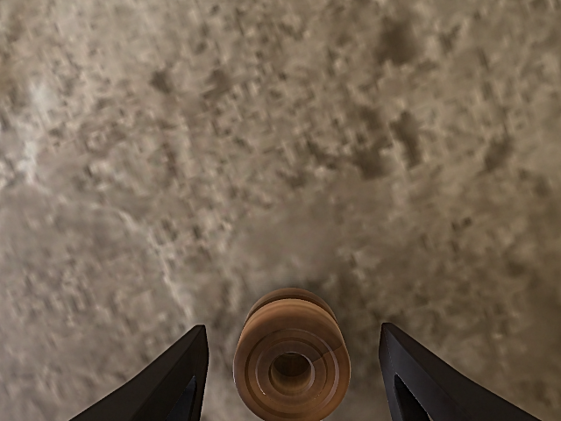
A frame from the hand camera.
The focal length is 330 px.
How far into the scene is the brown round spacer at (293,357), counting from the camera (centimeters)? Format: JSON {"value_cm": 11.1}
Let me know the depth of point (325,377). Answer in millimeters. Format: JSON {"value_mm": 91}
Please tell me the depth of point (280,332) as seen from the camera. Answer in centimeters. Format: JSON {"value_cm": 9.2}
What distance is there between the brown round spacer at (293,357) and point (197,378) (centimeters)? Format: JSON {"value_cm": 3.3}
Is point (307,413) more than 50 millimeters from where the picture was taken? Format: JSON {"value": true}
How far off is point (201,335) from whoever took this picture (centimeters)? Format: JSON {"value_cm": 9.8}
